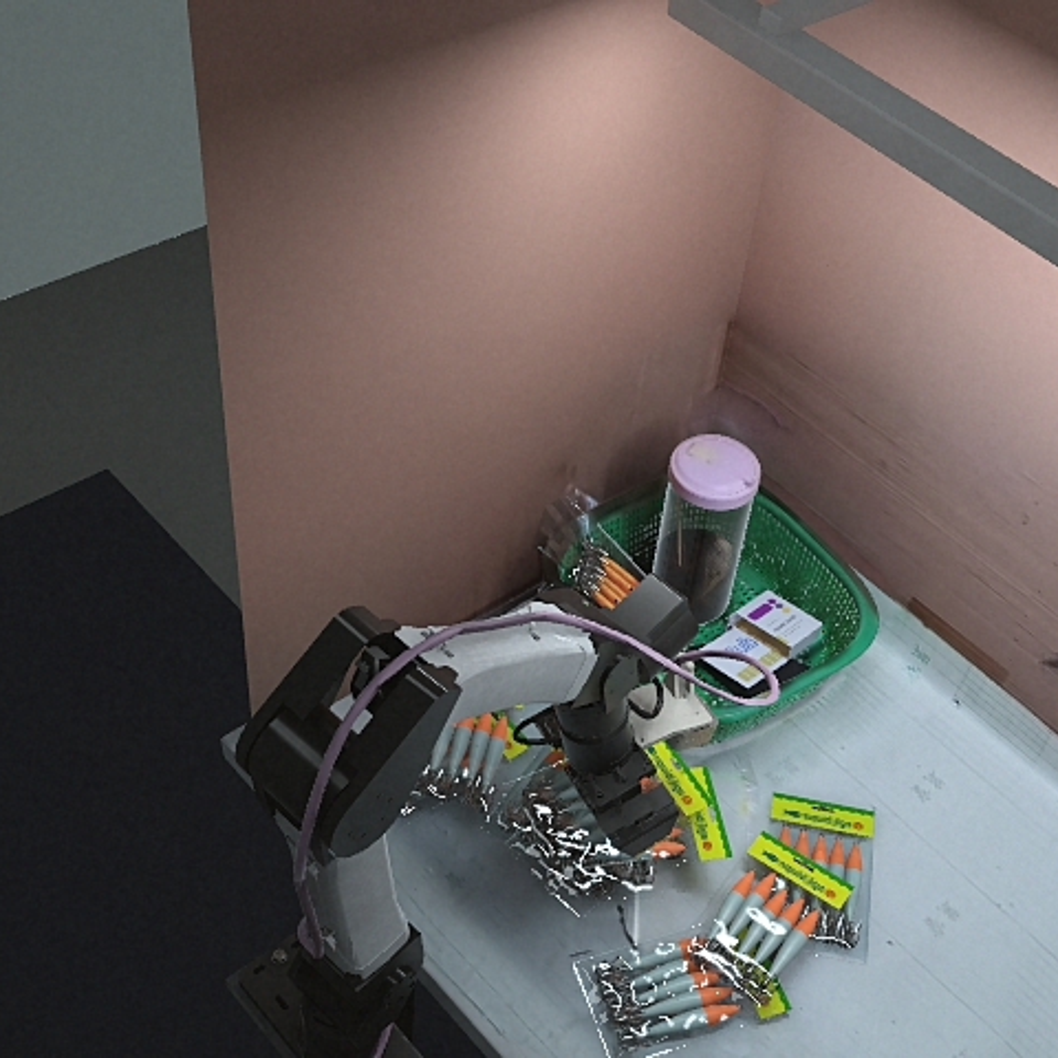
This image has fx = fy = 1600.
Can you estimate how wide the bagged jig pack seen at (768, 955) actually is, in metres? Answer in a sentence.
I'd estimate 0.10 meters.

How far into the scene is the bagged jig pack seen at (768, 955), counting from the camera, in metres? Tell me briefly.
1.35 meters or so.

